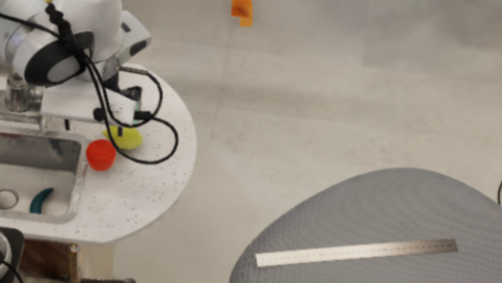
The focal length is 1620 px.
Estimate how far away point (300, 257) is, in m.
2.507
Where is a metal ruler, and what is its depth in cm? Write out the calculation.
Location: (373, 252)
Edges: (256, 260), (456, 244)
Apparent size = sqrt((456 - 256)**2 + (260 - 244)**2) = 201 px
True size ~ 31.2 cm
Distance from the camera = focal length * true size / apparent size = 1620 * 31.2 / 201 = 251.5 cm
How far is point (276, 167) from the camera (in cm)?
327.4
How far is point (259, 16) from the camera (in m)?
3.605
